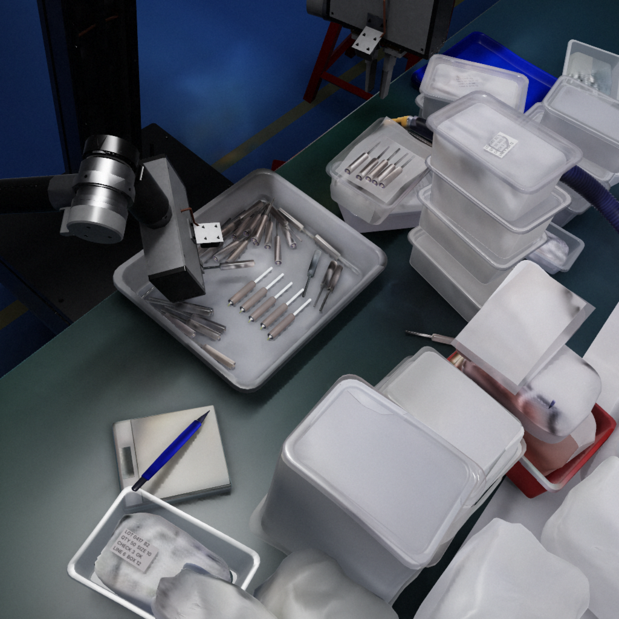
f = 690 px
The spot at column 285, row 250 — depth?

About 40.4 in

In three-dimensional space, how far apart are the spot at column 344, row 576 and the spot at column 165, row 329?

About 14.6 in

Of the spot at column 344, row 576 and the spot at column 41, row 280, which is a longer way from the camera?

The spot at column 41, row 280

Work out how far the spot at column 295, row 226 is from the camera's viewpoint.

About 41.3 in

